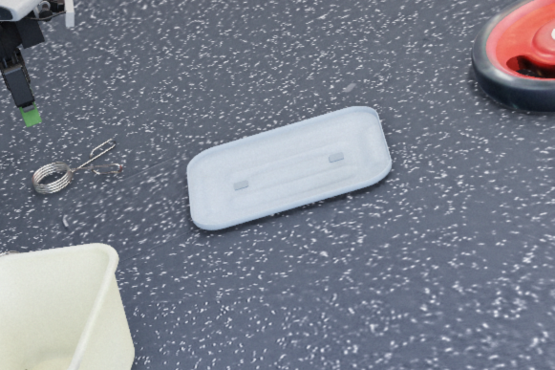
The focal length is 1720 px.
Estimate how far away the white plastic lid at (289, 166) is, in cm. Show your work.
Physical span ≈ 28.5 cm
Edge pixels: (189, 196), (384, 139)
Apparent span = √((384 − 189)² + (196 − 139)²) = 203 px
Depth = focal length × physical span ÷ apparent span = 1720 × 28.5 ÷ 203 = 241.5 cm
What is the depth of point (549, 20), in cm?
247.9
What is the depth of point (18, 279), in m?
2.16
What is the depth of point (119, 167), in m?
2.53
